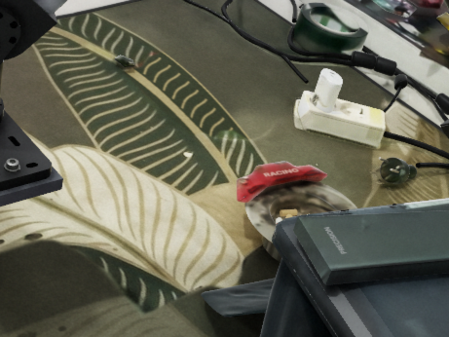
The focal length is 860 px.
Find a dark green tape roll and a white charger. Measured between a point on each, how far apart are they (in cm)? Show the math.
Dark green tape roll: pixel (321, 33), depth ~ 135.3 cm
White charger: pixel (327, 86), depth ~ 115.8 cm
Offset in the image plane ~ 11.1 cm
Depth offset = 135.3 - 115.8 = 19.5 cm
Straight-line distance = sqrt(offset in the image plane**2 + depth offset**2) = sqrt(11.1**2 + 19.5**2) = 22.4 cm
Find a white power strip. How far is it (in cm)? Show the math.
Location: (354, 129)
Edges: (298, 109), (384, 131)
Span in pixels = sqrt((384 - 298)**2 + (131 - 109)**2) = 89 px
True span ~ 12.5 cm
Distance = focal length * true span / span in pixels = 860 * 12.5 / 89 = 120.8 cm
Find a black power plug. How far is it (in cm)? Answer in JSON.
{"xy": [395, 170], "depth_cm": 109.8}
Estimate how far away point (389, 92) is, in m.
1.336
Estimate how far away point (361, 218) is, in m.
0.660
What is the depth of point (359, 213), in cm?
69.1
